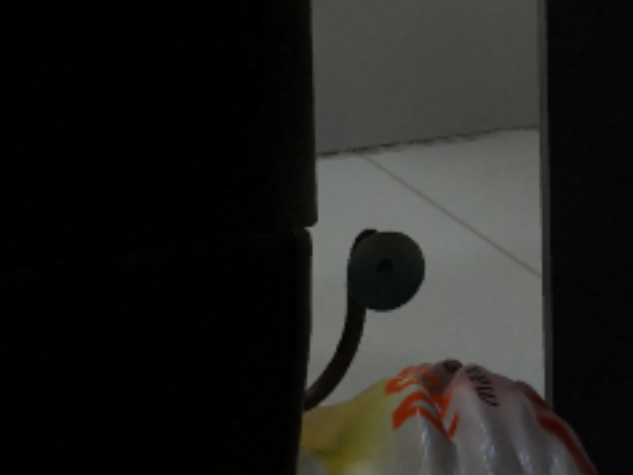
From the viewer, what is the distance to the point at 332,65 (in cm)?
422.0

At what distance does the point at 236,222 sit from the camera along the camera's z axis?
255.0 cm

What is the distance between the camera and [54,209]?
8.221 ft

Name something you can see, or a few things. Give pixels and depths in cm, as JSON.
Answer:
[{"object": "hose", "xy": [393, 268], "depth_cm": 258.4}]

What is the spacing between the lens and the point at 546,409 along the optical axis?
3087 mm

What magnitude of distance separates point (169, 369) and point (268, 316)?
7.2 centimetres

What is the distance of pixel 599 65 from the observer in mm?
3177

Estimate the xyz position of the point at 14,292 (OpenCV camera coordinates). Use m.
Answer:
(-0.185, 0.034, 2.509)

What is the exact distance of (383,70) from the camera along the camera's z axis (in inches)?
167.00

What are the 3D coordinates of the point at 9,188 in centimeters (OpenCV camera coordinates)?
(-18.7, -3.0, 249.2)

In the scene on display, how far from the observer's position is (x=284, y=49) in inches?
99.67

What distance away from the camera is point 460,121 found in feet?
14.068
